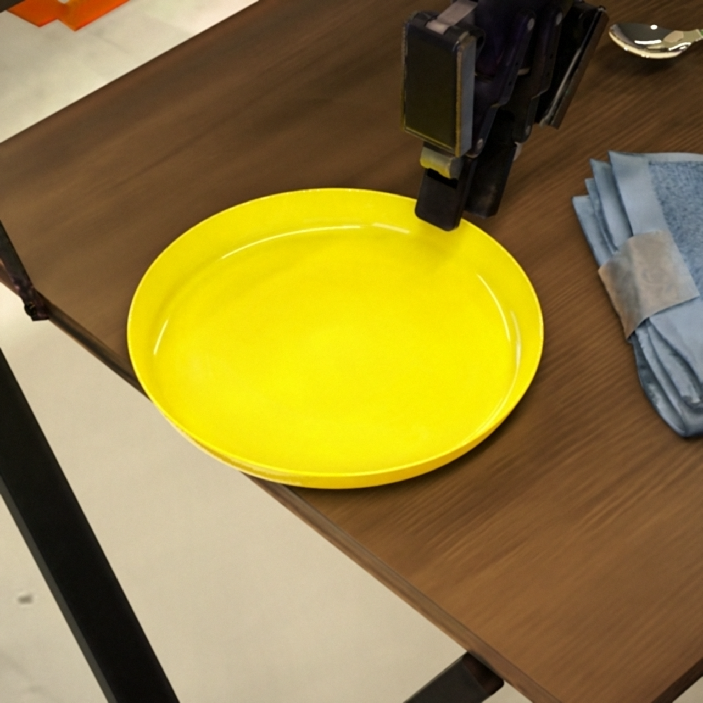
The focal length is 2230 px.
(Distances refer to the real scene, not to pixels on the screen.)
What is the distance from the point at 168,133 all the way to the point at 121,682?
27.6 cm

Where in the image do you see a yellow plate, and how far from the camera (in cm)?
[391,321], 100.9 cm

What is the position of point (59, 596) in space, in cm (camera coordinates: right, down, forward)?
(-14.5, 12.1, 110.8)

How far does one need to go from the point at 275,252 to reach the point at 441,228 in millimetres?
85

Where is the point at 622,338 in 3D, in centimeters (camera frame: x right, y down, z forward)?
(12.3, -0.6, 101.0)

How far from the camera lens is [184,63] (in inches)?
45.50

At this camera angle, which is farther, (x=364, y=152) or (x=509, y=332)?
(x=364, y=152)

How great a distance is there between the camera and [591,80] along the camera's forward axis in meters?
1.146

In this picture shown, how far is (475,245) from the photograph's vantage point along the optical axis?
3.385 feet

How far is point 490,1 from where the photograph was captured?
0.949m

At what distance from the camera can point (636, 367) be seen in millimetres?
997

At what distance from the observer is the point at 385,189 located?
108.4 centimetres

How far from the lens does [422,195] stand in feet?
3.316

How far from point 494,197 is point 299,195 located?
9.2cm

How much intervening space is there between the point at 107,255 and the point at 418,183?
15.6 centimetres

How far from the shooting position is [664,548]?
92.1 centimetres

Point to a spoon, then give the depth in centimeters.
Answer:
(657, 43), 115.8 centimeters

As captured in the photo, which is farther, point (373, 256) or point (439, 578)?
point (373, 256)

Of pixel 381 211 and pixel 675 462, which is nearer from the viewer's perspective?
pixel 675 462
